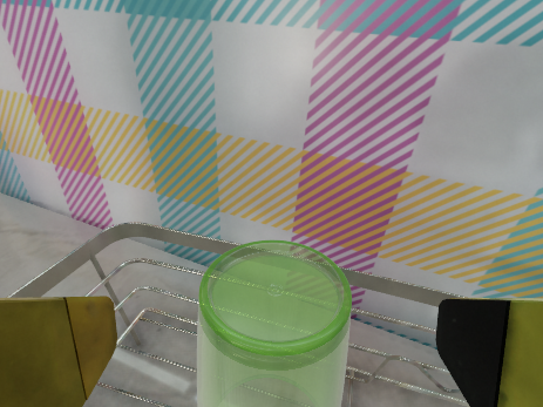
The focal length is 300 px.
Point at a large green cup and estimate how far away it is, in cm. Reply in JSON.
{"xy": [246, 344], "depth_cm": 9.2}
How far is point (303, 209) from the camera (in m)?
0.291
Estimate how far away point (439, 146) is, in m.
0.219
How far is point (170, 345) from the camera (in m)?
0.277
